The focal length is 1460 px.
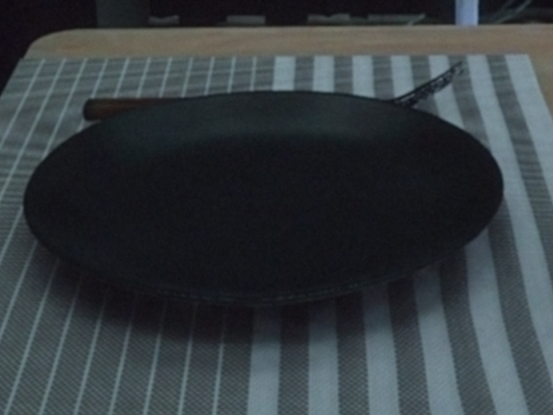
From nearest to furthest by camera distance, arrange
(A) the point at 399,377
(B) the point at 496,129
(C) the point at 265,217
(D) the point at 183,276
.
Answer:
(A) the point at 399,377 → (D) the point at 183,276 → (C) the point at 265,217 → (B) the point at 496,129

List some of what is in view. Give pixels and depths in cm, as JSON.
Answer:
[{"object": "black round plate", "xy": [379, 214], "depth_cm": 64.8}]

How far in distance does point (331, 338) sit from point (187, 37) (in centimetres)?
37.3

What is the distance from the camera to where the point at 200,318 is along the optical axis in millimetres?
595

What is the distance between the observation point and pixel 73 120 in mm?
786

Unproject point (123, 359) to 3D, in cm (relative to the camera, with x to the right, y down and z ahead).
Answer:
(-5.9, 5.9, 56.8)

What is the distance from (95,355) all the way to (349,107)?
8.61 inches

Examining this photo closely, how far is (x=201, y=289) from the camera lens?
1.924 feet

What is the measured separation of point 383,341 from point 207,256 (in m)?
0.091

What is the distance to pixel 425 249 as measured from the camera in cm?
60.1

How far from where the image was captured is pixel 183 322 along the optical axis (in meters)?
0.592

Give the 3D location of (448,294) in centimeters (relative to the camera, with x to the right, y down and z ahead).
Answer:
(7.2, 3.6, 60.6)

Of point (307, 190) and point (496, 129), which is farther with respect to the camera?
point (496, 129)

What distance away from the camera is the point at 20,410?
1.769ft

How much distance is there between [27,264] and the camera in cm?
64.1

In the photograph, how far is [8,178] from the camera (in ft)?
2.365

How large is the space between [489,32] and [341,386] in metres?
0.411

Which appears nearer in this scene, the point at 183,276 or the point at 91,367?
the point at 91,367
